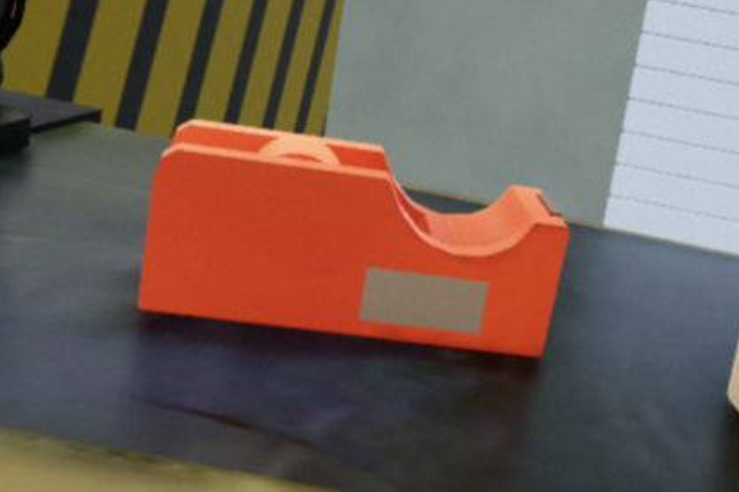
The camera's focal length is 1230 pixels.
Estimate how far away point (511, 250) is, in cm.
28.9
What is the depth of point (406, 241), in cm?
28.5
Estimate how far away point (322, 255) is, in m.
0.28
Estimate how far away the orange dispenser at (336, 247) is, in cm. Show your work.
Physical size: about 9.6 cm
Edge pixels: (148, 224), (560, 276)
Size in pixels = sqrt((560 - 148)^2 + (276 - 224)^2) = 415 px
Distance from the camera = focal length * physical size / size in pixels = 1230 * 9.6 / 415 = 28.5 cm
